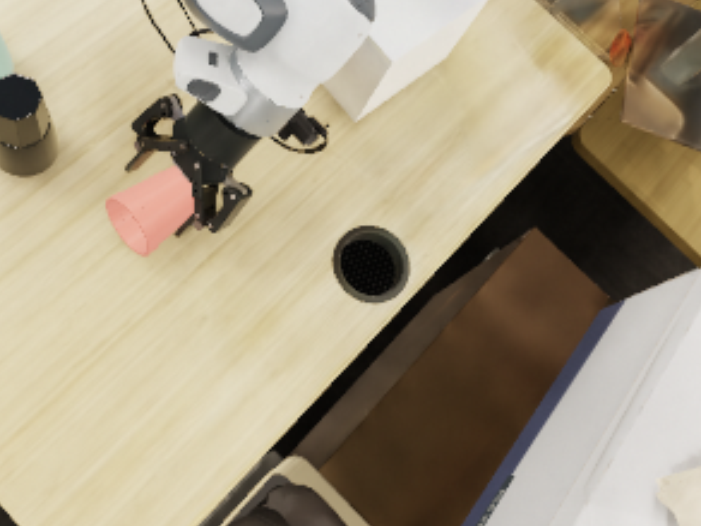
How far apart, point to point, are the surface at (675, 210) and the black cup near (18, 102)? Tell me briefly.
0.98 metres or so.
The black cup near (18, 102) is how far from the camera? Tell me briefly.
About 0.88 metres from the camera.
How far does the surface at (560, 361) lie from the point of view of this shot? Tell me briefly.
Roughly 1.51 metres.
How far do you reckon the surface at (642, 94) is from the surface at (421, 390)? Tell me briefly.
Around 0.58 metres.
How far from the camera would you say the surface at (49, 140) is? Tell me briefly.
Roughly 0.96 metres from the viewpoint.
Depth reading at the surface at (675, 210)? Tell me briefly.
Somewhere near 1.40 metres.
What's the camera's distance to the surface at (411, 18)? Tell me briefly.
Estimated at 0.98 metres.
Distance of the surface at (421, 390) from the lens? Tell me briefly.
Around 1.44 metres.
